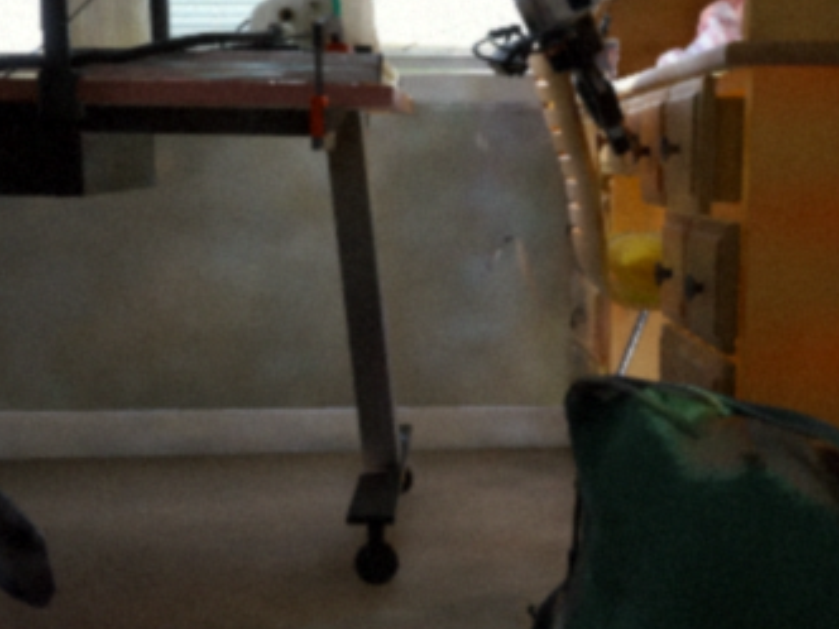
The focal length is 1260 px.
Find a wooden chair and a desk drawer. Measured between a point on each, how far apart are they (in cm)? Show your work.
Wooden chair: pixel (590, 261), depth ≈ 183.4 cm
Desk drawer: pixel (696, 145), depth ≈ 135.0 cm
Difference in the image plane ≈ 11.7 cm
Depth difference = 183.4 − 135.0 = 48.4 cm
Distance = √(difference in the image plane² + depth difference²) = √(11.7² + 48.4²) = 49.8 cm
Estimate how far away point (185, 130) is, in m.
1.913
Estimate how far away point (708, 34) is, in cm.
203.5
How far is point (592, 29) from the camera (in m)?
1.529
